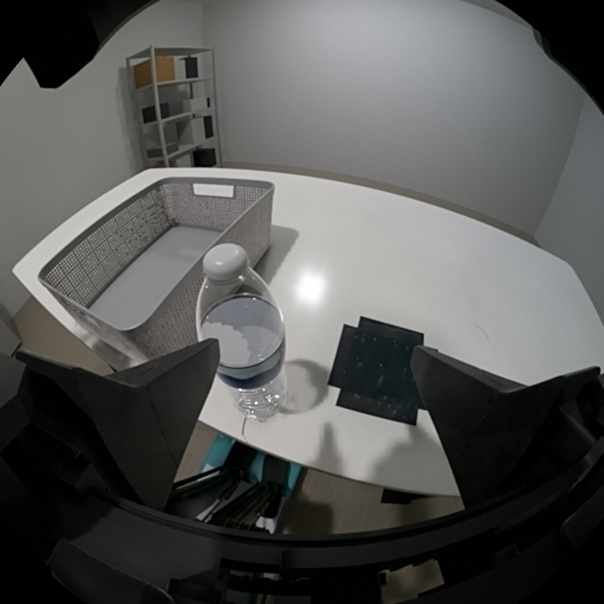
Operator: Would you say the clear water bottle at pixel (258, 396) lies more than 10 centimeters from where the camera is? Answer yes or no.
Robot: yes
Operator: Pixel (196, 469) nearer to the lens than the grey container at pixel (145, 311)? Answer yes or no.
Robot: no
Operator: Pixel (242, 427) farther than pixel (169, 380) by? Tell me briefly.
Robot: Estimated 19.3 centimeters.
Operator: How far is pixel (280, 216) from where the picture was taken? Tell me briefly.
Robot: About 57.7 centimeters.
